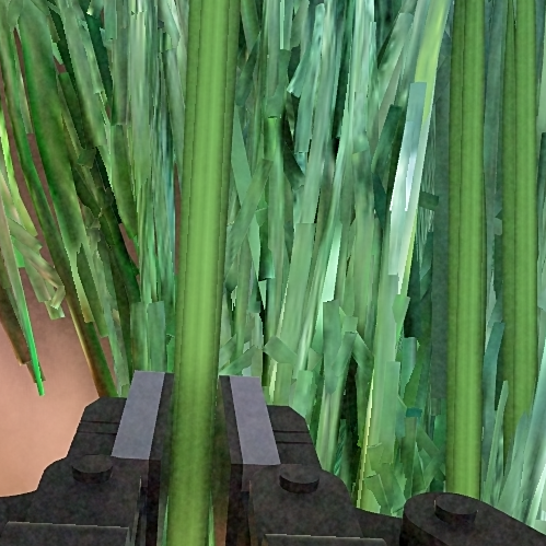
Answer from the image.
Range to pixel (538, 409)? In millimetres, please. 206
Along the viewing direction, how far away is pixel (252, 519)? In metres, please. 0.108
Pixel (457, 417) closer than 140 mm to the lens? No.
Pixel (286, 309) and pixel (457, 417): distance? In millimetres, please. 45
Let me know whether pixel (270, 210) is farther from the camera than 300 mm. No.
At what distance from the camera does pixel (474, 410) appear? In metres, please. 0.207
